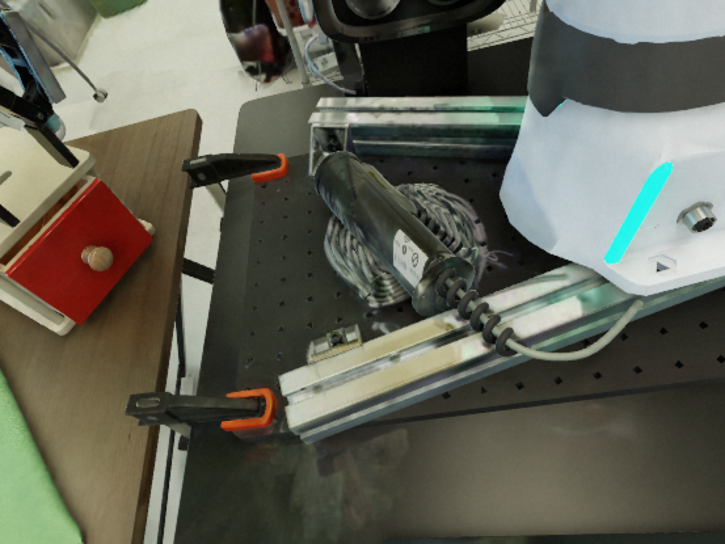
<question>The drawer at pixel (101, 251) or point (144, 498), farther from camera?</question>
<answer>the drawer at pixel (101, 251)</answer>
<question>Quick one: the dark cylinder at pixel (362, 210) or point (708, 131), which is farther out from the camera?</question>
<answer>the dark cylinder at pixel (362, 210)</answer>
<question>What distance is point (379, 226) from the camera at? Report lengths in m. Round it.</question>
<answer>about 0.36 m</answer>
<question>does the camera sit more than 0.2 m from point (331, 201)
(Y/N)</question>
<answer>Y</answer>
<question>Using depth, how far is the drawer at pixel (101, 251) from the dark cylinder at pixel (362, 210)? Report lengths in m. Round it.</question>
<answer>about 0.25 m</answer>
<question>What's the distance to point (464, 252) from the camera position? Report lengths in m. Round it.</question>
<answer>about 0.38 m</answer>
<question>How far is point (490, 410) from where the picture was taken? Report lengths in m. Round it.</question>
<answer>about 0.32 m</answer>
